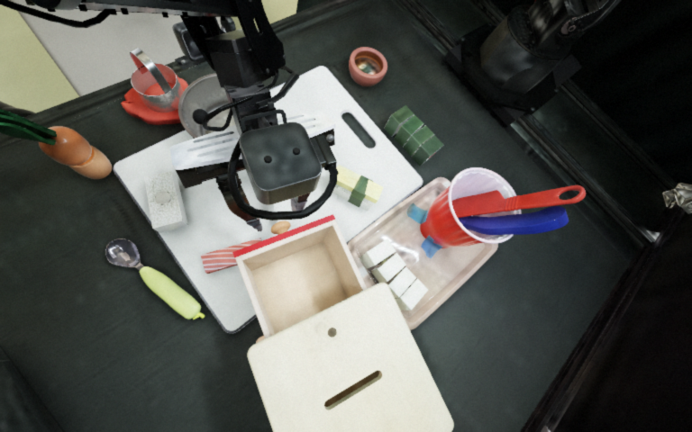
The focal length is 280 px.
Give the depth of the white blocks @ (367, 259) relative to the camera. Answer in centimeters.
39.1
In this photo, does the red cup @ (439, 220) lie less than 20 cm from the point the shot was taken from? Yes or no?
No.
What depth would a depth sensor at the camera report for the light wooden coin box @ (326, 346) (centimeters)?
26.8
